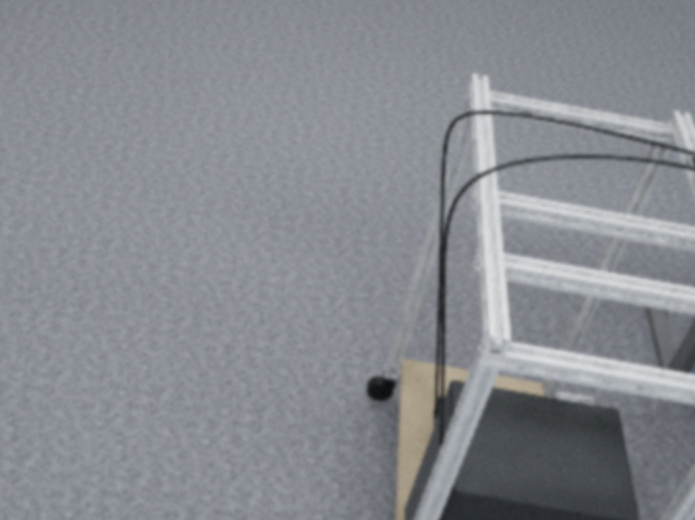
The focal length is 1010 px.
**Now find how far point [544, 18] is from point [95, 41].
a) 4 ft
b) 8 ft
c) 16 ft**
a)

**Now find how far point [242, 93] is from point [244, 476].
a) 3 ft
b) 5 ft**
a)

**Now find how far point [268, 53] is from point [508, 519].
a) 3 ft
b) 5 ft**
b)

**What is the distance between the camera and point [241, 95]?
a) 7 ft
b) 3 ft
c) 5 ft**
a)

